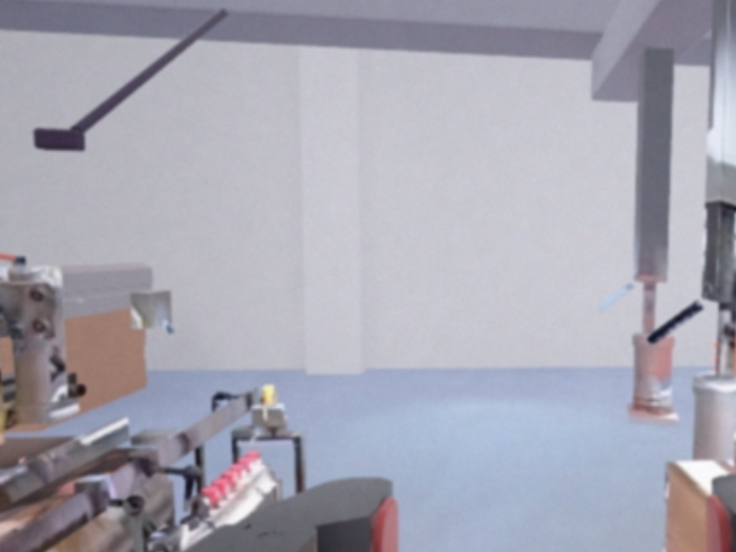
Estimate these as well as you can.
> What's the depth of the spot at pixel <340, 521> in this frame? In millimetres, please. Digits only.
166
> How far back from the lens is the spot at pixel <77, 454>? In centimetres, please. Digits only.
100.2
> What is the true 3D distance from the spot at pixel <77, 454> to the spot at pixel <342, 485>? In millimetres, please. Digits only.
896
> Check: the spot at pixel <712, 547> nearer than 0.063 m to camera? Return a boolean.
False
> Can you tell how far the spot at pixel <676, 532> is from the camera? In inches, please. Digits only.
12.7
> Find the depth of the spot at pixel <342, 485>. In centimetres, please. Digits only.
20.5
